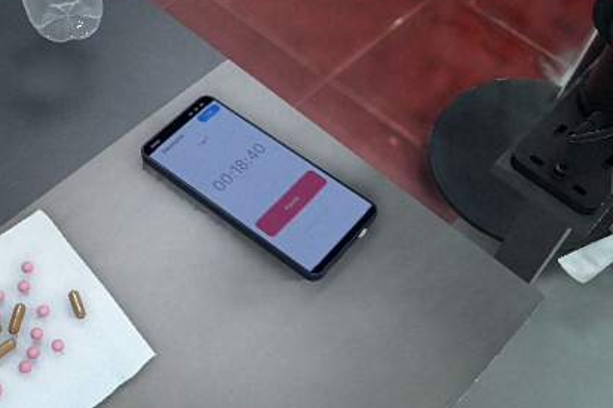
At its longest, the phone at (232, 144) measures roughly 16.6 centimetres.
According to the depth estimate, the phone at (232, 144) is 57.4 centimetres from the camera.
